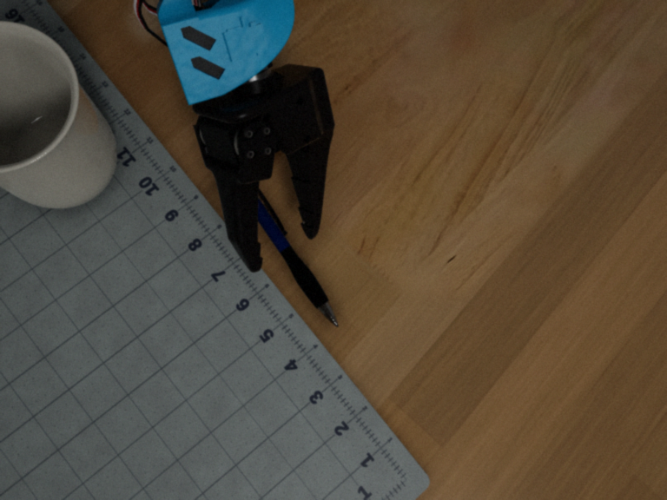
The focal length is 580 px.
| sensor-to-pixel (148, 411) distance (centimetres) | 36.0 |
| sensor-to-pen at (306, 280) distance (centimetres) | 37.4 |
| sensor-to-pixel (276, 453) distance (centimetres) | 36.3 |
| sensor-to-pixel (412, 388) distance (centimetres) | 38.0 |
